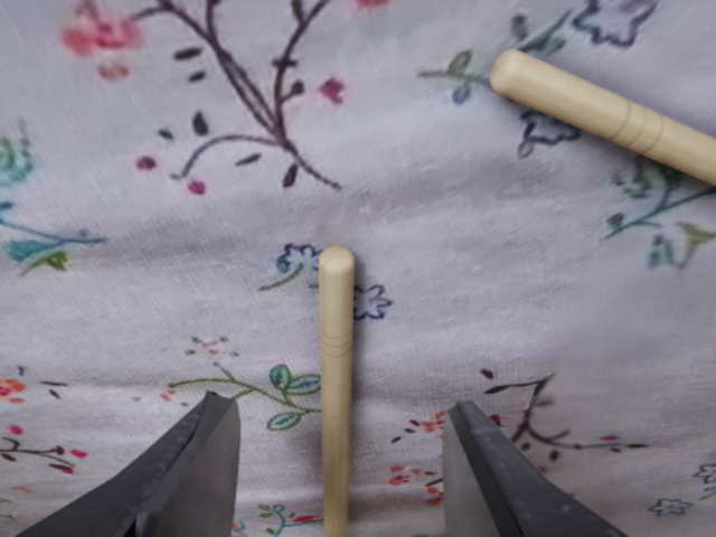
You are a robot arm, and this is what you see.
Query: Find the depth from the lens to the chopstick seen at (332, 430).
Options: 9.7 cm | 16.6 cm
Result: 16.6 cm
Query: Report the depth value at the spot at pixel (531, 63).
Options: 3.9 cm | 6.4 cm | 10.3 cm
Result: 10.3 cm
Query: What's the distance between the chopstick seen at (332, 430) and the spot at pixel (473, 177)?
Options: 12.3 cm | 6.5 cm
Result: 6.5 cm
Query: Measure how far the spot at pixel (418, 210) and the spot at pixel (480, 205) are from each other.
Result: 0.9 cm
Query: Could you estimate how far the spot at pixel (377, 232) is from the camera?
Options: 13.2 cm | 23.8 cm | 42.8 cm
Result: 13.2 cm
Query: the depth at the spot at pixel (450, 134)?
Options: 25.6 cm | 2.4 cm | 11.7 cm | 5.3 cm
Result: 11.7 cm
